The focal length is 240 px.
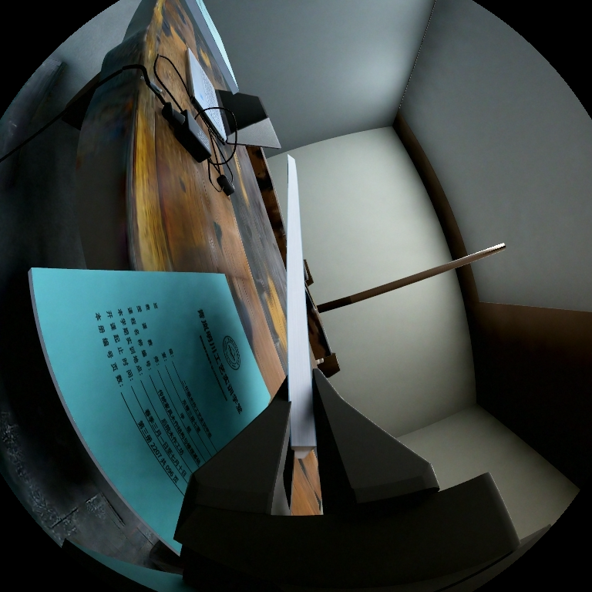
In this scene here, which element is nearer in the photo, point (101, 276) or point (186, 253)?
point (101, 276)

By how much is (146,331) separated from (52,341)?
3.20 inches

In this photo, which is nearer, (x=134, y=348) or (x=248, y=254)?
(x=134, y=348)

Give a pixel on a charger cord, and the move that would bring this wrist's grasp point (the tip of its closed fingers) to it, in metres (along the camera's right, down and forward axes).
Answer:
(225,183), offset (-0.161, -0.294, 0.363)

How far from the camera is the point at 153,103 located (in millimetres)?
216

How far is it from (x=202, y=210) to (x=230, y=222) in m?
0.147

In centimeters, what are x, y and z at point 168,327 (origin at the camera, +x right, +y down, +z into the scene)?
(-10.7, 2.6, 17.9)

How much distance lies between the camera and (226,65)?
0.157 m

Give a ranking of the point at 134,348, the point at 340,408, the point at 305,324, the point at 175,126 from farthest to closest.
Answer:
the point at 175,126, the point at 134,348, the point at 305,324, the point at 340,408

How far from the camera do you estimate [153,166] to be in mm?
208

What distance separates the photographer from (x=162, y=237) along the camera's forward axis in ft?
0.680

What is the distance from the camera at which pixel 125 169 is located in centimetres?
16.0

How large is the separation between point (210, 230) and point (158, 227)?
0.513 ft

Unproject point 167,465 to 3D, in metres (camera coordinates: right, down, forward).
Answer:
(-0.085, 0.112, 0.113)

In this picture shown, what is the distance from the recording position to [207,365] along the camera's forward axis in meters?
0.220

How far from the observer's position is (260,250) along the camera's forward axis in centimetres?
69.2

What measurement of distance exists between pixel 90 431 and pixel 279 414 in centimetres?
10.1

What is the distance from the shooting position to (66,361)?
74 millimetres

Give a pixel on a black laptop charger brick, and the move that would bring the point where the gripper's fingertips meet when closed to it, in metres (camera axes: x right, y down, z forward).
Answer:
(198, 140), offset (-0.164, -0.297, 0.199)
